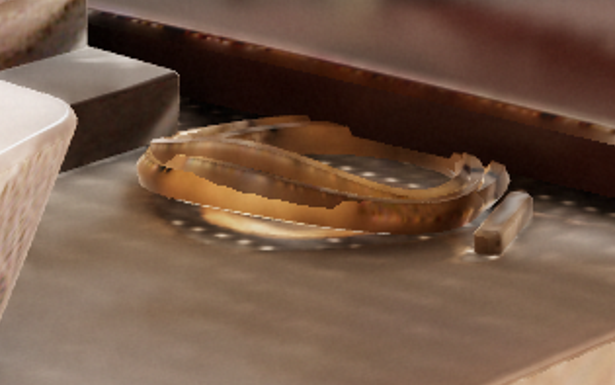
* **Euclidean distance the dark rounded slab @ 571,112 to the small brownish bar @ 510,221:** 0.025 m.
* **the dark rounded slab @ 571,112 depth:** 0.630 m.
* **the small brownish bar @ 510,221 depth:** 0.612 m.
* **direct distance the point at 377,219–the point at 8,172:** 0.091 m.
* **camera range to the point at 30,30:** 0.655 m.
